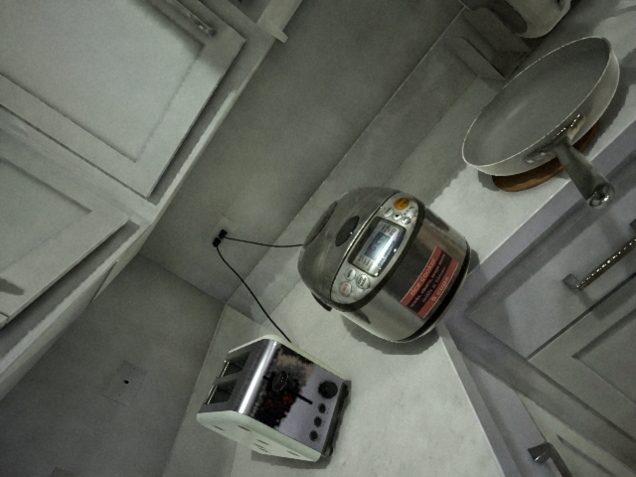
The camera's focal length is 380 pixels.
what is the distance from camera to the wall socket at (216, 229) minus the distance to the toaster at (296, 404)
(in m)

0.663 m

what is the distance from camera to the spot at (82, 376) minus the distance to the rice cooker at (376, 282)
(in m)

0.351 m

what is the distance from camera to the spot at (227, 55) minus the distance to the pan at (549, 122)
(in m)

0.131 m

what is the distance from camera to the spot at (45, 184) minus the distance to the spot at (359, 391)
(in m)

0.109 m

What's the distance from my viewpoint to the spot at (455, 244)? (in m)

0.576 m

Give the depth of the spot at (311, 418) relative to the camera. (in m)

0.637 m

